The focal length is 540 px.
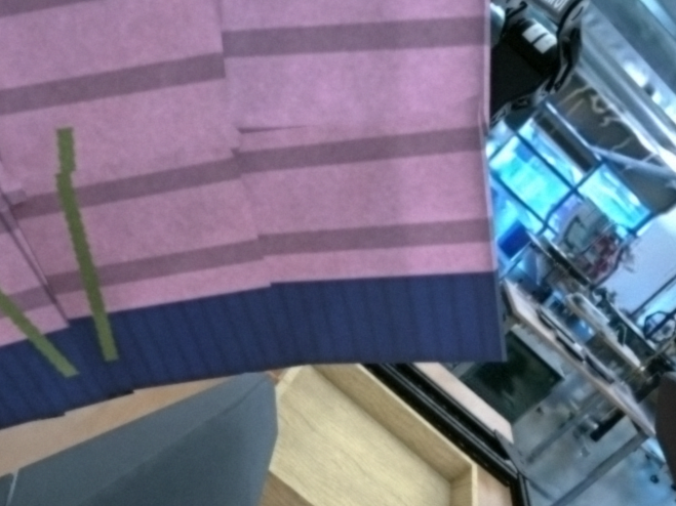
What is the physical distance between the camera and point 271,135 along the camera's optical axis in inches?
6.39

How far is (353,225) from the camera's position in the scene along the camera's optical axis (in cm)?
16.3

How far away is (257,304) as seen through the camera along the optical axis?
7.28 inches

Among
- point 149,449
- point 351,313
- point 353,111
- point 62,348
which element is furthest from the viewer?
point 62,348

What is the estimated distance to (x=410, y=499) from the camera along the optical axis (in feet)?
1.710

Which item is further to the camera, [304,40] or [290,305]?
[290,305]

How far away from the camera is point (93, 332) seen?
0.663 feet

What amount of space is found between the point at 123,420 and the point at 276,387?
0.114 m

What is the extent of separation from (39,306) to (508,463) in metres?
0.647

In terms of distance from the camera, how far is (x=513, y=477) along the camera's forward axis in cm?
66.9

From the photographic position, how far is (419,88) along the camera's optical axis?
0.144 meters

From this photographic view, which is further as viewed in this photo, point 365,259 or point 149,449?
point 365,259

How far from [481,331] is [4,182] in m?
0.151

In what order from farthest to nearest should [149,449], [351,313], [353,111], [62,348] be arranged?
[62,348]
[351,313]
[353,111]
[149,449]

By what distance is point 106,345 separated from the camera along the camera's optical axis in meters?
0.203

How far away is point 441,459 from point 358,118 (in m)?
0.520

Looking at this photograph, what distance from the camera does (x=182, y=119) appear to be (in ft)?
0.555

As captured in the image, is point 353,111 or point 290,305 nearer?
point 353,111

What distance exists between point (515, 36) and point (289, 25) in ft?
1.604

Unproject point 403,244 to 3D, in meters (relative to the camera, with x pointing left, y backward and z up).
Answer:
(-0.020, -0.159, 0.002)

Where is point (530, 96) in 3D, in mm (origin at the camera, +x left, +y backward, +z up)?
(-212, -569, 170)

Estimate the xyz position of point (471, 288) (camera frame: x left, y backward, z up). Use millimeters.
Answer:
(-40, -157, -11)

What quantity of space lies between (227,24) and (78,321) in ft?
0.362
